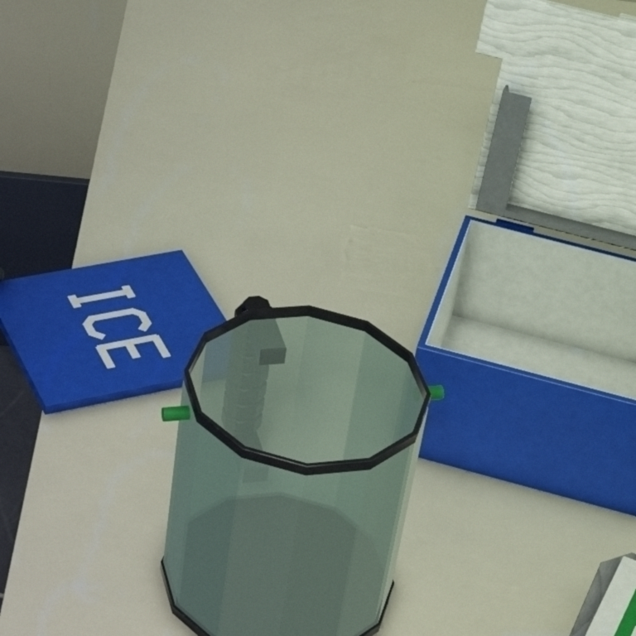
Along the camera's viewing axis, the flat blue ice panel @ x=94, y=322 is 1.094 metres out.
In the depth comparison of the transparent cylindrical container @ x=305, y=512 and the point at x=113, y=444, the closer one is the transparent cylindrical container @ x=305, y=512.
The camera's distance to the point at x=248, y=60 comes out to 1.321 metres.
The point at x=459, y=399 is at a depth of 1.024 metres.
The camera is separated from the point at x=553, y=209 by 1.092 metres.
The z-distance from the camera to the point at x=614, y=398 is 1.000 metres.
